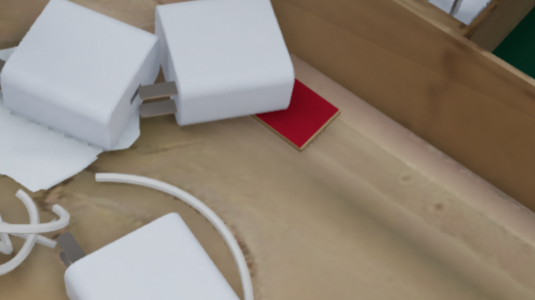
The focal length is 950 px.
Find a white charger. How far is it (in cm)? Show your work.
Location: (68, 83)
Edges: (42, 124), (89, 8)
Size in the image = sqrt((89 - 42)^2 + (124 - 8)^2) = 125 px
Physical size ≈ 5.3 cm
Depth = focal length * physical size / size in the image = 950 * 5.3 / 125 = 40.3 cm
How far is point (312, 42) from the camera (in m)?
0.427
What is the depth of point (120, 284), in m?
0.347
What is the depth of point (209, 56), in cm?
39.6
